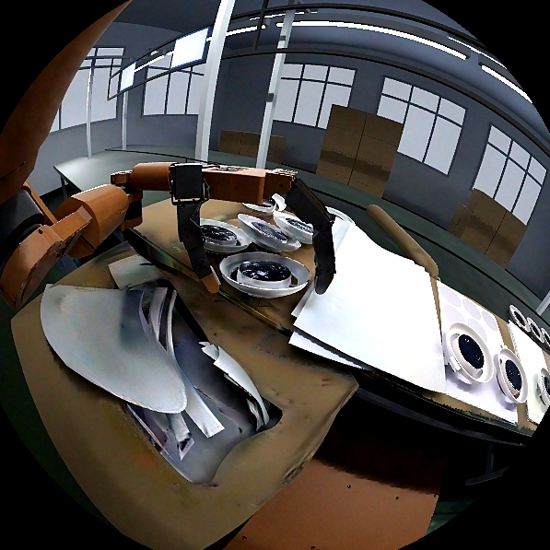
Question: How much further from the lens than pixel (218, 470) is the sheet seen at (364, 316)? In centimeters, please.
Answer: Around 16.2 cm.

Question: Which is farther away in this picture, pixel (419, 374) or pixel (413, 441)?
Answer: Pixel (413, 441).

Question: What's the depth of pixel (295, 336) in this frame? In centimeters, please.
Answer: Around 28.3 cm.

